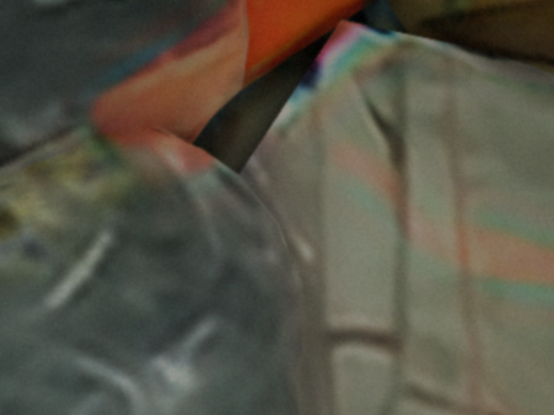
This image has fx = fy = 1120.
Operator: Depth reading at the surface at column 32, row 335?
Robot: 7.7 inches
Operator: How far from the surface at column 541, row 396 is the surface at column 251, row 335?
Robot: 2.4 inches
Operator: what is distance of the surface at column 251, row 335 to the camera
Robot: 8.1 inches
Operator: the depth at the surface at column 82, row 31?
Robot: 8.0 inches
Operator: How far would I have to move to get from the surface at column 349, row 239 to the surface at column 387, row 385 in a straight line?
Robot: 1.2 inches
Operator: Under 20 inches from the camera, the surface at column 541, row 396? Yes or no?
Robot: yes
